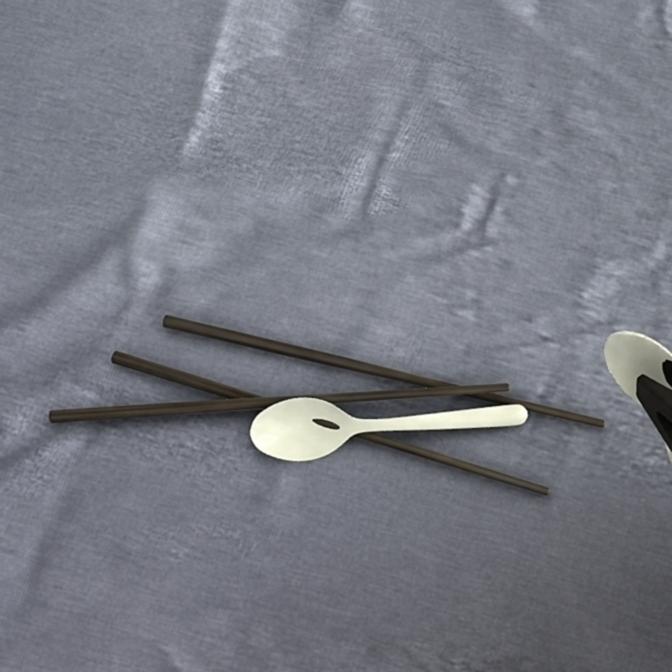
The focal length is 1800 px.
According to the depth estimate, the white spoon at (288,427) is 96 cm from the camera.
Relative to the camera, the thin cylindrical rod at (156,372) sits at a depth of 98 cm.
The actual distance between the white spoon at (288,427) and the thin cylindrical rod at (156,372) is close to 8 cm.
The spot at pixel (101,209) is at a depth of 103 cm.
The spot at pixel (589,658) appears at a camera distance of 91 cm.
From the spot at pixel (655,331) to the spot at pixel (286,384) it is 21 cm.
